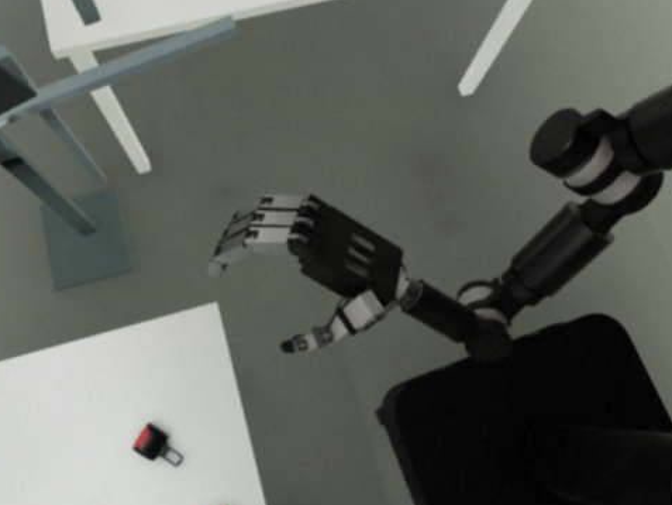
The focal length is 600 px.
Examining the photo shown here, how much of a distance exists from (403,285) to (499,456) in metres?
0.852

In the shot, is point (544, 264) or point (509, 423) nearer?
point (544, 264)

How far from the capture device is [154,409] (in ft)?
3.571

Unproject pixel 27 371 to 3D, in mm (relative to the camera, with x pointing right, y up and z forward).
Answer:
(-566, -219, 1082)

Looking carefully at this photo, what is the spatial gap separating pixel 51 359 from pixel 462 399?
3.051 feet

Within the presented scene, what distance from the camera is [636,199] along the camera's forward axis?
2.348ft

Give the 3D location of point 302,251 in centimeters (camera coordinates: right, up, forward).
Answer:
(-4.2, 0.1, 73.5)

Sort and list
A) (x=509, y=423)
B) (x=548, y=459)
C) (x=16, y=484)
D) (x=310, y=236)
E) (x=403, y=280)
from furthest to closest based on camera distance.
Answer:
1. (x=509, y=423)
2. (x=548, y=459)
3. (x=16, y=484)
4. (x=403, y=280)
5. (x=310, y=236)

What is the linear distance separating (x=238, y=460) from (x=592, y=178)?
2.475ft

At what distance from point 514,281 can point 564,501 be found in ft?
2.850

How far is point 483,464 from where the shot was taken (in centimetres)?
145.2

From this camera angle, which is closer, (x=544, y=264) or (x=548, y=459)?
(x=544, y=264)

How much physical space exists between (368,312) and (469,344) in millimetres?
197

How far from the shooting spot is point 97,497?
41.14 inches

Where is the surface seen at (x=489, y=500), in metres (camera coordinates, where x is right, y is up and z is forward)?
(0.352, -0.569, 1.435)

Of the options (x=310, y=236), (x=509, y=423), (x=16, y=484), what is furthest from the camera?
(x=509, y=423)

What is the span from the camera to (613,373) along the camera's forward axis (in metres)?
1.535

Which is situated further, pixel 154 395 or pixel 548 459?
pixel 548 459

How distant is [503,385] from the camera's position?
150.1cm

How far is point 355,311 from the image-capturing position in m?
0.736

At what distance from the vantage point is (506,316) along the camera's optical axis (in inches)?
33.93

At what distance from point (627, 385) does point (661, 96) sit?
1103 millimetres

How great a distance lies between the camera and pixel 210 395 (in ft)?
3.622
